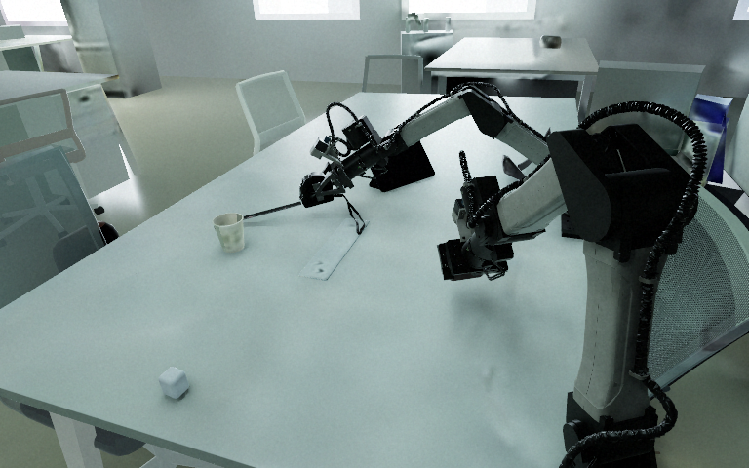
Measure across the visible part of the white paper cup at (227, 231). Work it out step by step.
Physical size ≈ 9.9 cm
Edges: (227, 213), (227, 252)
Apparent size = 252 - 213 = 39 px
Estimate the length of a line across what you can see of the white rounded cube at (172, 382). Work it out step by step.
Physical size ≈ 4.6 cm
Edges: (162, 391), (185, 372)
Apparent size = sqrt((185 - 162)^2 + (391 - 372)^2) = 30 px
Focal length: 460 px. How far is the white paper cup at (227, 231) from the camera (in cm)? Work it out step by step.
Distance from the camera = focal length * physical size / apparent size = 460 * 9.9 / 39 = 116.8 cm
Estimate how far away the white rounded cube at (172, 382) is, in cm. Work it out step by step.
Distance from the camera = focal length * physical size / apparent size = 460 * 4.6 / 30 = 70.5 cm
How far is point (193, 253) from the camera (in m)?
1.143
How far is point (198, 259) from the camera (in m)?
1.118
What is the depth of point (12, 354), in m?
0.848
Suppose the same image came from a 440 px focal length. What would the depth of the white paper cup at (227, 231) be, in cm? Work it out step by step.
Distance from the camera = focal length * physical size / apparent size = 440 * 9.9 / 39 = 111.7 cm
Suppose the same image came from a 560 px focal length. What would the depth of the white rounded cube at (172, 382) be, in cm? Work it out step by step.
Distance from the camera = focal length * physical size / apparent size = 560 * 4.6 / 30 = 85.9 cm
